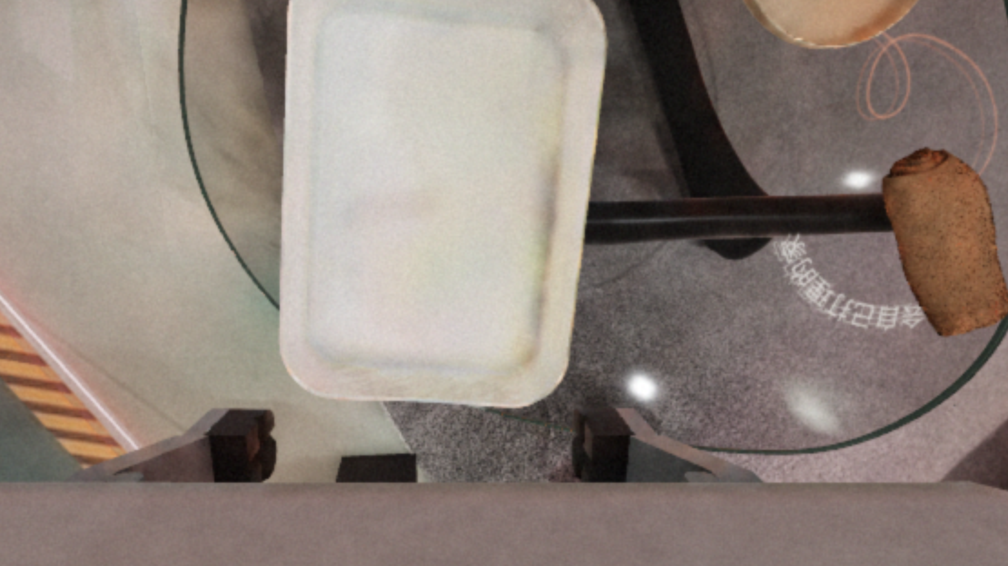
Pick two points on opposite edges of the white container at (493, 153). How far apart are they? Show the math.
Physical span ≈ 26.0 cm
Edges: (283, 172), (590, 186)
Span in pixels = sqrt((590 - 283)^2 + (186 - 172)^2) = 307 px
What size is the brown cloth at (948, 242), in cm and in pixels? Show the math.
Physical span ≈ 19.0 cm
Edges: (923, 148), (972, 330)
Span in pixels = sqrt((972 - 923)^2 + (330 - 148)^2) = 188 px
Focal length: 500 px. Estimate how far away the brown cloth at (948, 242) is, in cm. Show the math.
Depth = focal length * physical span / span in pixels = 500 * 19.0 / 188 = 50.5 cm
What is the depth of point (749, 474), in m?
0.093
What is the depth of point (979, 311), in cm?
49.8
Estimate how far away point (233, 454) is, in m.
0.112
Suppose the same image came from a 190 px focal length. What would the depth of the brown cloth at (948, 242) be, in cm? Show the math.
Depth = focal length * physical span / span in pixels = 190 * 19.0 / 188 = 19.2 cm
